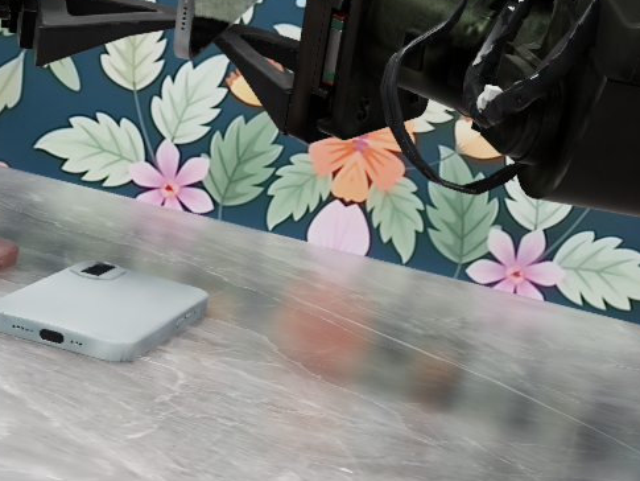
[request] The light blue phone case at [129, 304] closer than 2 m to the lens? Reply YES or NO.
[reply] YES.
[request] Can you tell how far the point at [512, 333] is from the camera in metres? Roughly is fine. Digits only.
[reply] 1.1
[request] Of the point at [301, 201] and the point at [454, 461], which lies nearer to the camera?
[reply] point at [454, 461]
